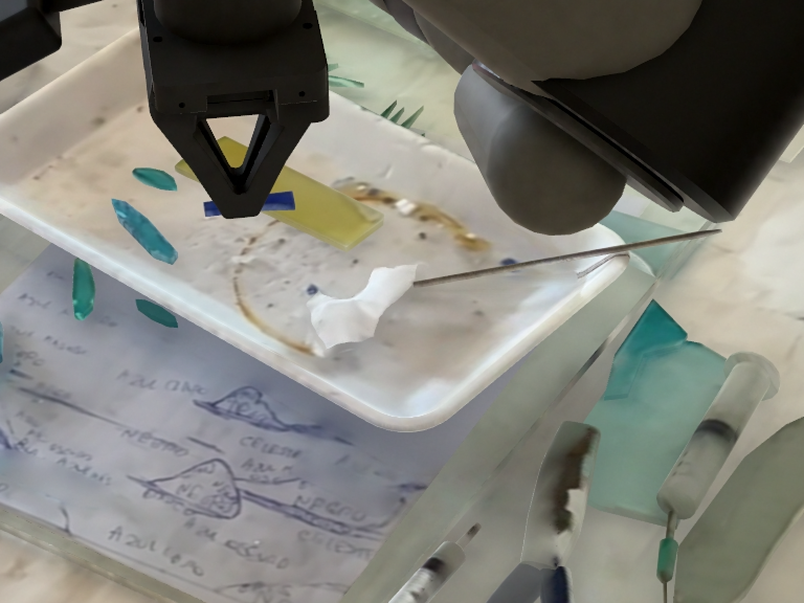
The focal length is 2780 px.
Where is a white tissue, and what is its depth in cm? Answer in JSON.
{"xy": [342, 315], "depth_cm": 112.4}
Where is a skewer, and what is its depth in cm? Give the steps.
Pixel: (664, 241)
Edge pixels: (413, 285), (722, 230)
Span in pixels = √((722 − 413)² + (285 − 230)²) = 314 px
Physical span ≈ 12.8 cm
Distance = focal length × physical span / span in pixels = 2780 × 12.8 / 314 = 113.3 cm
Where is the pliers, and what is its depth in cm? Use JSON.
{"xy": [558, 519], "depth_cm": 103.2}
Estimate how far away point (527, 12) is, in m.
0.624
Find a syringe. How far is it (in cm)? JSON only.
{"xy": [728, 414], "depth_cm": 107.2}
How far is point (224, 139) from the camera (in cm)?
122.2
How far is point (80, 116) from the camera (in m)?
1.240
